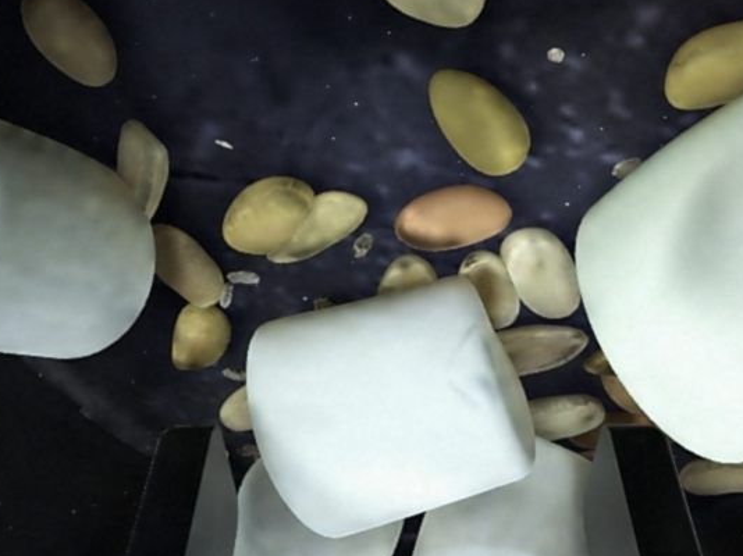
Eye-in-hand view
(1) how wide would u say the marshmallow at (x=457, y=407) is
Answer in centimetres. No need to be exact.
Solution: 3
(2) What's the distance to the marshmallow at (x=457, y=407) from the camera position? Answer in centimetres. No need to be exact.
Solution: 9
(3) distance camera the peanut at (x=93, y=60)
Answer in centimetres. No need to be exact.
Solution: 9
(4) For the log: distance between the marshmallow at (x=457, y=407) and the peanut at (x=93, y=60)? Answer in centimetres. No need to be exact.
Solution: 6
